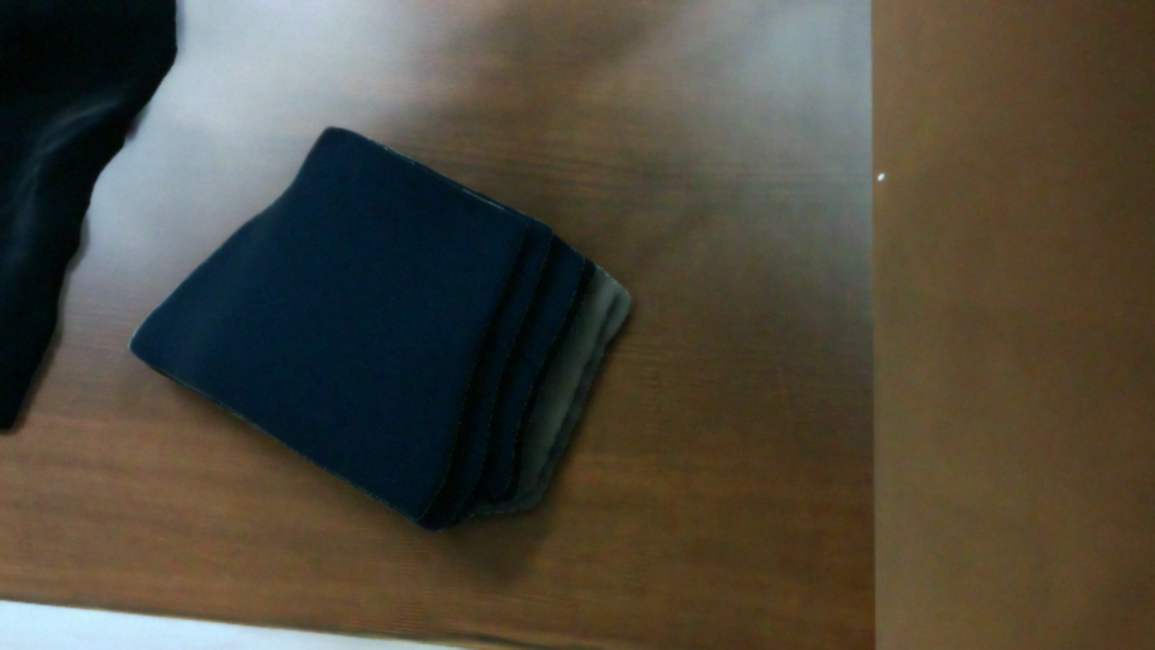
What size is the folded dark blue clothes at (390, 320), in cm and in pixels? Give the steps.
Actual size ≈ 28.7 cm
Endpoints: (236, 231), (535, 405)
Size in pixels = √((535 - 236)² + (405 - 231)²) = 346 px
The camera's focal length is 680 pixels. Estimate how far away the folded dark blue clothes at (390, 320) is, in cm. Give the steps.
Distance from the camera = focal length × actual size / size in pixels = 680 × 28.7 / 346 = 56.4 cm
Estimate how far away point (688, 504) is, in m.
0.557
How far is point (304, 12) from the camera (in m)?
0.664
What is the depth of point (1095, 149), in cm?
33.6
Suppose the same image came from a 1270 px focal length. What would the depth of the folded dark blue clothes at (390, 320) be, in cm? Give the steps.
Distance from the camera = focal length × actual size / size in pixels = 1270 × 28.7 / 346 = 105.3 cm
